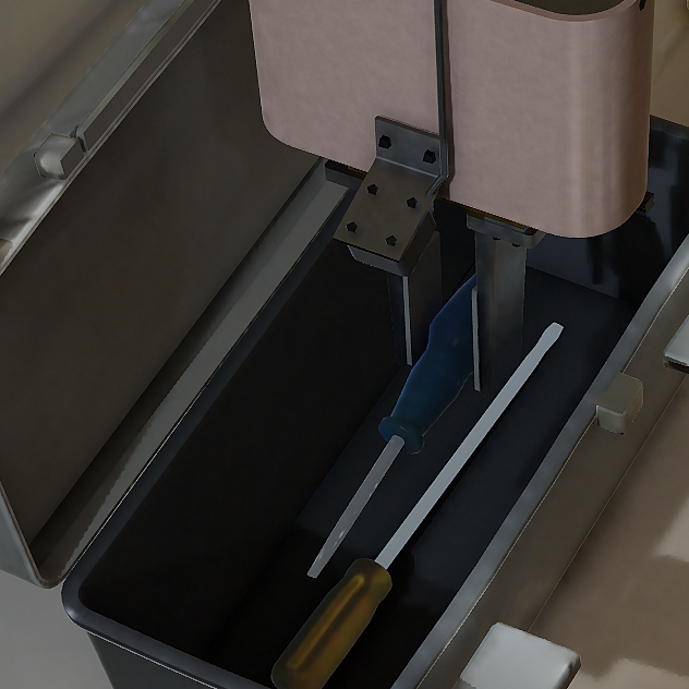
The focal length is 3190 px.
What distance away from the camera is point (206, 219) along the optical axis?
1.22 metres

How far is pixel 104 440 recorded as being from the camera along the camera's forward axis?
3.931ft

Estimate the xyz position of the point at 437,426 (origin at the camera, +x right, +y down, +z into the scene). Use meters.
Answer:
(0.039, 0.034, 1.323)

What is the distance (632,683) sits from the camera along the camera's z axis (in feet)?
4.07

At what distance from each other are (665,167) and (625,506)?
13.9 centimetres

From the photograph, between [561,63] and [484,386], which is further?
[484,386]

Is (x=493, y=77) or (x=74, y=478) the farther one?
(x=74, y=478)

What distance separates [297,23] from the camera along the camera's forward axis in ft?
3.63

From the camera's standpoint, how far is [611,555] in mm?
1279

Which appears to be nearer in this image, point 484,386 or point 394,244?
point 394,244

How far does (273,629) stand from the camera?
1.26m

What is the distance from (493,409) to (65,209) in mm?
253

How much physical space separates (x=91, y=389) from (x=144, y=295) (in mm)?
43

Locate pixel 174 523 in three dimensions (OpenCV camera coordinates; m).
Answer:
(-0.064, 0.068, 1.209)

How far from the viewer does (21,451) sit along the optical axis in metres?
1.15

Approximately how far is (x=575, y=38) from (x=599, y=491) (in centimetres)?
27.7

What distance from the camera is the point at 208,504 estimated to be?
48.36 inches
